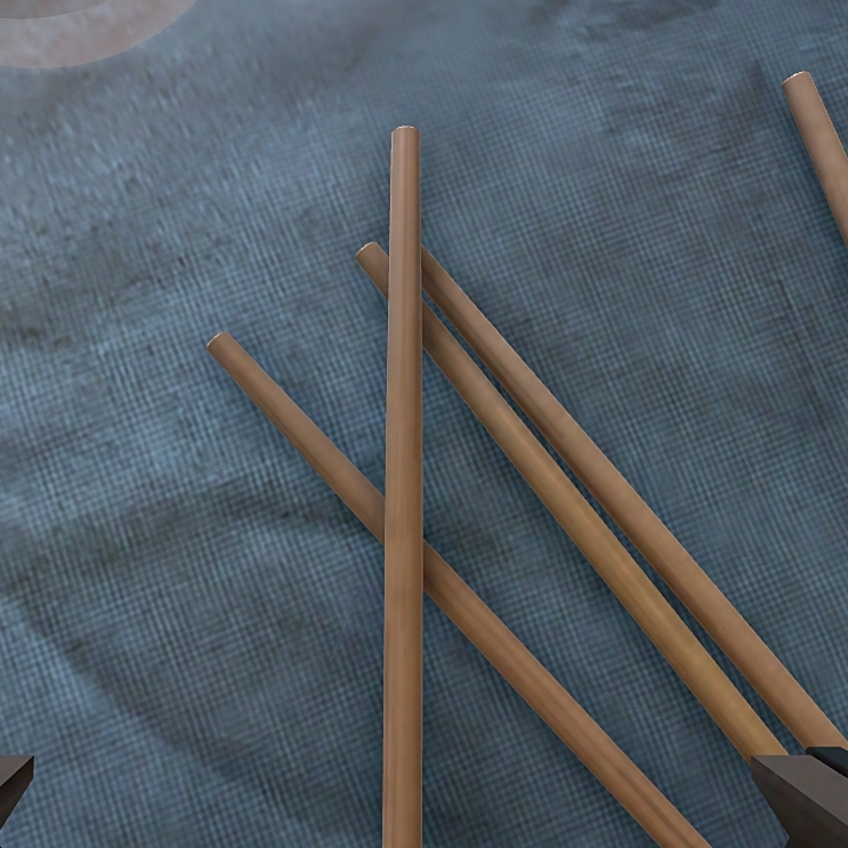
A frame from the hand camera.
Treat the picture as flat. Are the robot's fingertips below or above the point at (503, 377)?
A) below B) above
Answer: A) below
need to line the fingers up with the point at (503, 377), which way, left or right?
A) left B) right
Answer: B) right
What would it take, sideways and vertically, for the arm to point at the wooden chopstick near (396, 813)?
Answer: right 0.2 centimeters, then down 1.1 centimeters
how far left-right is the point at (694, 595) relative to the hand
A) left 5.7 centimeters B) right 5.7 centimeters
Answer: B) right 5.7 centimeters
